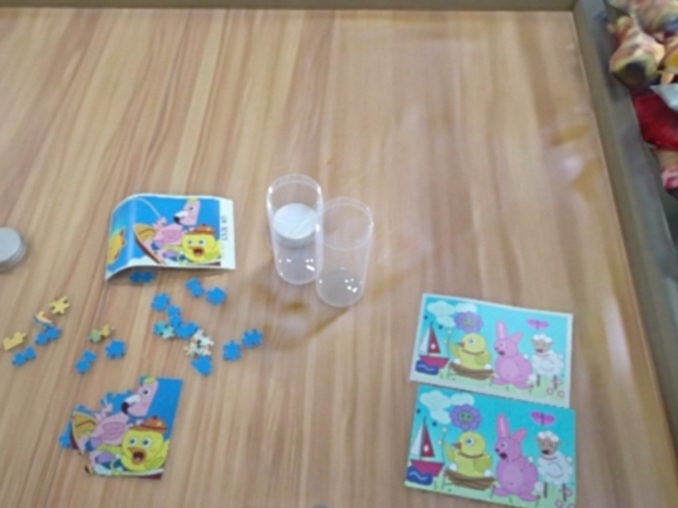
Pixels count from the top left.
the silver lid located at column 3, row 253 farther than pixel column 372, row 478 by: 0.12 m
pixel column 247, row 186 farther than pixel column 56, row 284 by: 0.09 m
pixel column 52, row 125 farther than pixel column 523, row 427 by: 0.23 m
